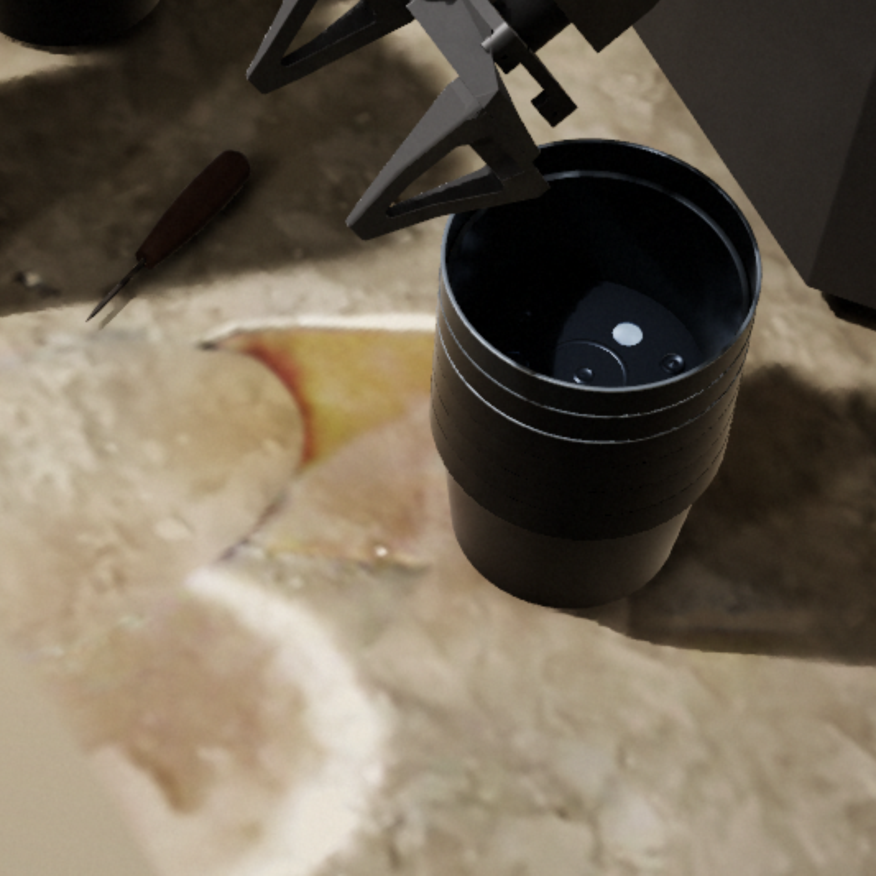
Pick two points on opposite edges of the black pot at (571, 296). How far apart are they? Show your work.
Physical span ≈ 14.4 cm
Opposite edges: (440, 250), (757, 303)
Span in pixels = sqrt((757 - 440)^2 + (303 - 250)^2) = 321 px
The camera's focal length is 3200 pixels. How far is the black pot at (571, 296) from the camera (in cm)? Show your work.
Depth = focal length * physical span / span in pixels = 3200 * 14.4 / 321 = 143.6 cm
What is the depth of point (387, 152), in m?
1.720
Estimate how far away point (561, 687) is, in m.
1.519
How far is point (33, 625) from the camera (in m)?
1.515
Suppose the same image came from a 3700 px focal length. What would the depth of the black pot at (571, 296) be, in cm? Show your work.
Depth = focal length * physical span / span in pixels = 3700 * 14.4 / 321 = 166.0 cm
